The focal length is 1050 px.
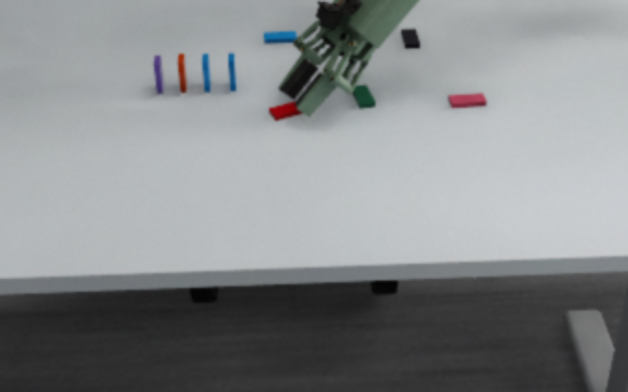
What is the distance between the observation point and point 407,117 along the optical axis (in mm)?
1261

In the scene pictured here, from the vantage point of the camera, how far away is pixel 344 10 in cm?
122.2

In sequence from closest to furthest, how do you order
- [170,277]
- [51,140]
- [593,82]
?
[170,277], [51,140], [593,82]

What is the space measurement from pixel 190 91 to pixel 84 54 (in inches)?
7.06

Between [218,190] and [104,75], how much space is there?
0.996 ft

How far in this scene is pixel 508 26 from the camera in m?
1.449

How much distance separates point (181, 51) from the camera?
1.405 meters

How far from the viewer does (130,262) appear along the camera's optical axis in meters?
1.052

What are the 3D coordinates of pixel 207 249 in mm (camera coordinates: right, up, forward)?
(-108, -54, 1066)

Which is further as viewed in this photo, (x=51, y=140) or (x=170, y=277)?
(x=51, y=140)

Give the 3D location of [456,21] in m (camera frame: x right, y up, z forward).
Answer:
(0.201, 0.247, 1.465)

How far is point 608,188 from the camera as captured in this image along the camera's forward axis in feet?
3.730

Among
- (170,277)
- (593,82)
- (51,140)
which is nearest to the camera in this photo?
(170,277)

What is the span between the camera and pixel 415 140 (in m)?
1.221

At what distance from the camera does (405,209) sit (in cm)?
111.4

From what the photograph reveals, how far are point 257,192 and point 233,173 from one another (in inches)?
1.80

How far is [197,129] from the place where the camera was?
1.249 metres

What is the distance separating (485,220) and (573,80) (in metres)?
0.326

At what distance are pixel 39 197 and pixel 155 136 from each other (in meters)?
0.161

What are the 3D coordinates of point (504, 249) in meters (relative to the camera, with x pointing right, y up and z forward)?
(0.194, -0.055, 1.056)

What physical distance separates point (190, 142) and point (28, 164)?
0.182 m
